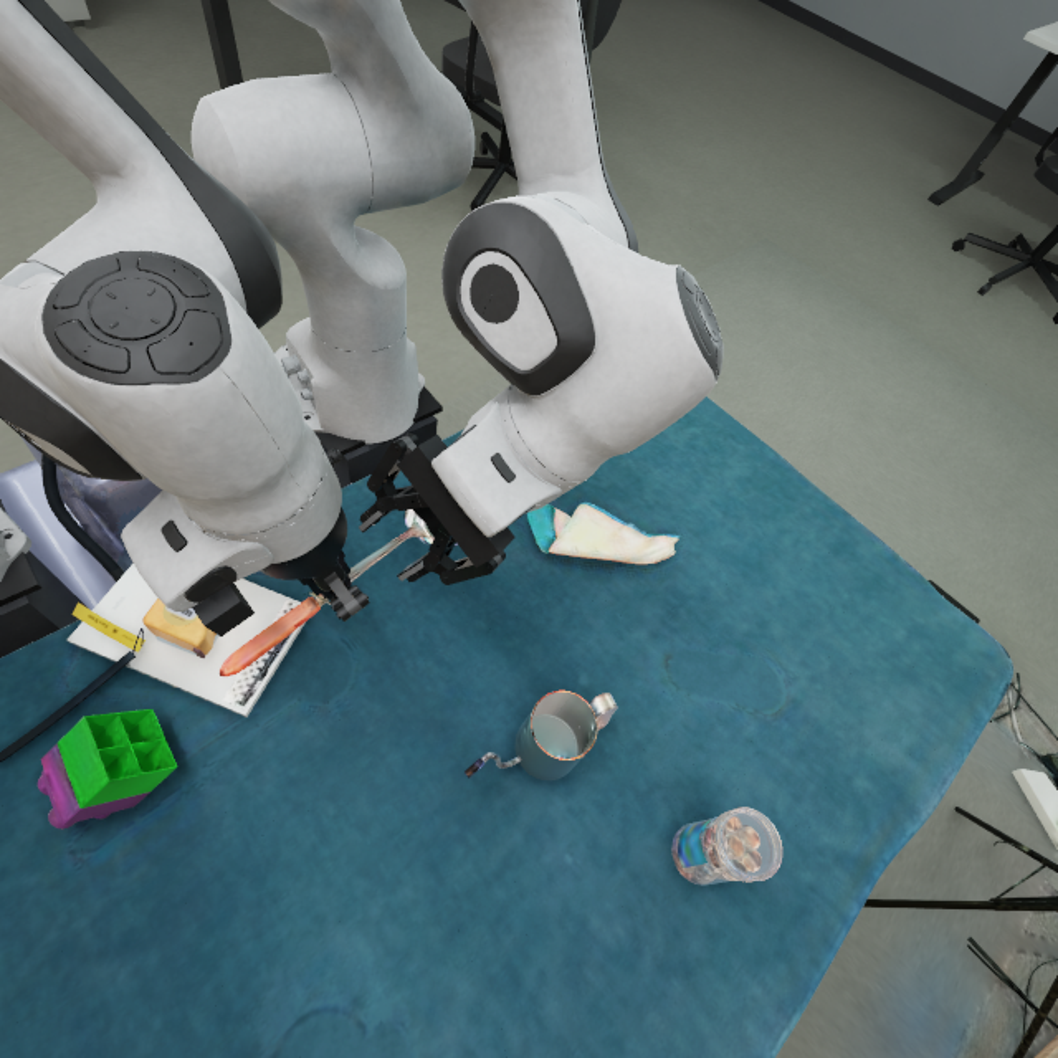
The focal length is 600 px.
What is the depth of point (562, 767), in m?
0.560
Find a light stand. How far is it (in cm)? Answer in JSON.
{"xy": [1027, 905], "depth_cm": 101.2}
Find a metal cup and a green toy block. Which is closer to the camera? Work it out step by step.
Metal cup: at (557, 746), depth ~ 62.0 cm
Green toy block: at (100, 759), depth ~ 47.2 cm
Compare the depths: 47.2 < 62.0
Answer: green toy block
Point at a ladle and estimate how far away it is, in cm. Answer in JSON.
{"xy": [265, 637], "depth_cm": 52.7}
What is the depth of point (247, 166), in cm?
47.7
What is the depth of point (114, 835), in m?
0.517
